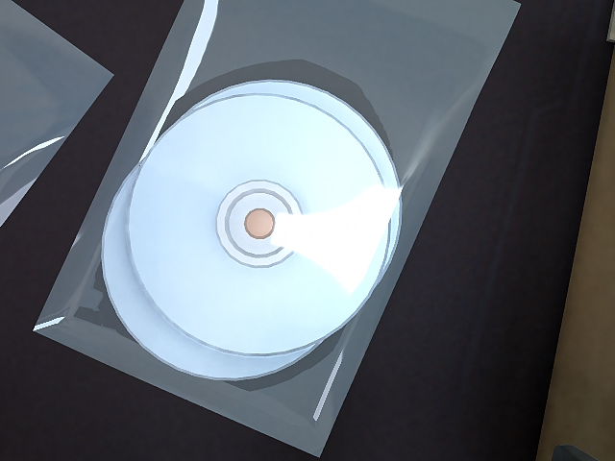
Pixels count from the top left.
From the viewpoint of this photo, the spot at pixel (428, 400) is 7.2 inches away.
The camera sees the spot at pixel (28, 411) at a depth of 7.0 inches.
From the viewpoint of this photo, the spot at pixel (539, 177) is 7.4 inches away.
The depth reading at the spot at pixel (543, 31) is 7.4 inches.
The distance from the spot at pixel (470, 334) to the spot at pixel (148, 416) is 3.8 inches.
